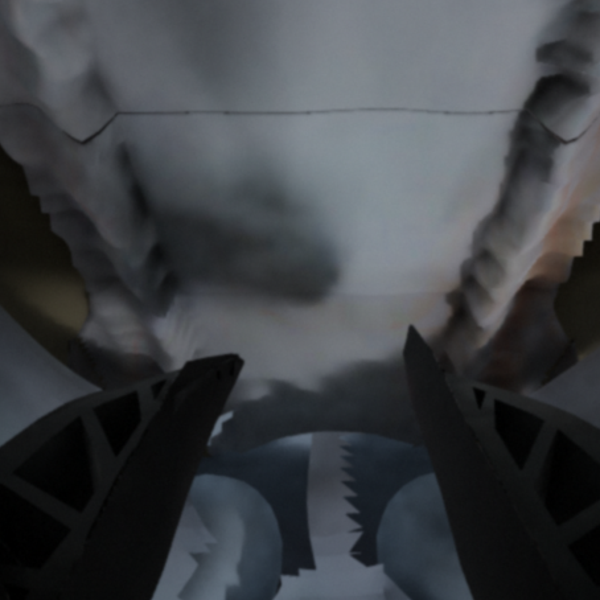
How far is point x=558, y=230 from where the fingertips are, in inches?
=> 2.5 in
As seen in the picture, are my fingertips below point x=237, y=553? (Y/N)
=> N
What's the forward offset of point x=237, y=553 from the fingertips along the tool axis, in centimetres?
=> 0.8 cm
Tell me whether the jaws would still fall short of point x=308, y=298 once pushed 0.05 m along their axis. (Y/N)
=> N
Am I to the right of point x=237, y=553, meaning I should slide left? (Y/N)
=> Y
